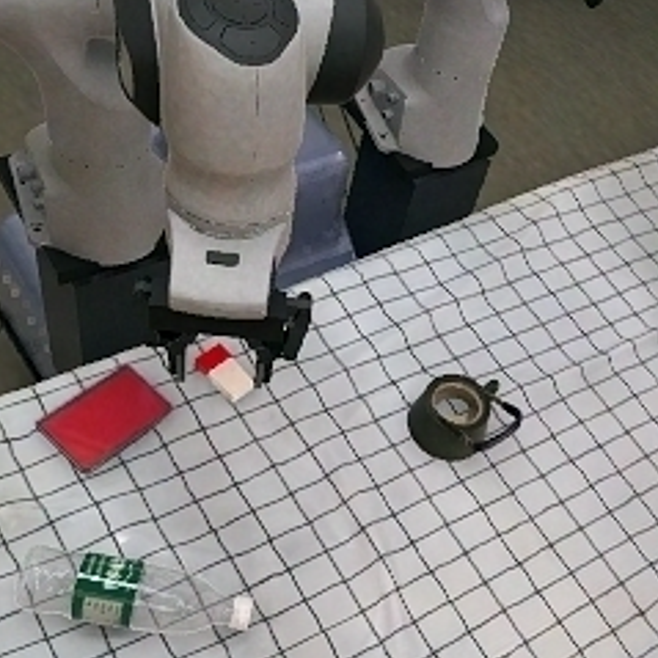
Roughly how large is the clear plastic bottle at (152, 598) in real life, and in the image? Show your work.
Physical size ≈ 19.8 cm
Edges: (16, 573), (233, 613)
Size in the image = √((233 − 16)² + (613 − 573)²) = 221 px
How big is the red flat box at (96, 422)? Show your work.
Physical size ≈ 12.5 cm
Edges: (57, 451), (151, 384)
Size in the image = √((151 − 57)² + (451 − 384)²) = 115 px
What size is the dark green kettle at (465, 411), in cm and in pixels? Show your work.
Physical size ≈ 12.3 cm
Edges: (418, 447), (500, 386)
Size in the image = √((500 − 418)² + (447 − 386)²) = 102 px
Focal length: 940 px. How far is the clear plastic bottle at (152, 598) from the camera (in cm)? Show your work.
Depth = focal length × physical size ÷ size in the image = 940 × 19.8 ÷ 221 = 84.2 cm
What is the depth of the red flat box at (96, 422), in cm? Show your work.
Depth = focal length × physical size ÷ size in the image = 940 × 12.5 ÷ 115 = 102.2 cm
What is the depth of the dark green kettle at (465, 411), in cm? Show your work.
Depth = focal length × physical size ÷ size in the image = 940 × 12.3 ÷ 102 = 113.4 cm
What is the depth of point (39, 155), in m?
1.09
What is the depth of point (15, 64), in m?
2.36
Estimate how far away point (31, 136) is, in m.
1.12
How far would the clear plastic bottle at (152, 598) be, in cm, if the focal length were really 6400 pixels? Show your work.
Depth = focal length × physical size ÷ size in the image = 6400 × 19.8 ÷ 221 = 573.4 cm
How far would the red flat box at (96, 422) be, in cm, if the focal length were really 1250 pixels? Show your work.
Depth = focal length × physical size ÷ size in the image = 1250 × 12.5 ÷ 115 = 135.9 cm
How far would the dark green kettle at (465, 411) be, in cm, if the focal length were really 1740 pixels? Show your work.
Depth = focal length × physical size ÷ size in the image = 1740 × 12.3 ÷ 102 = 209.8 cm
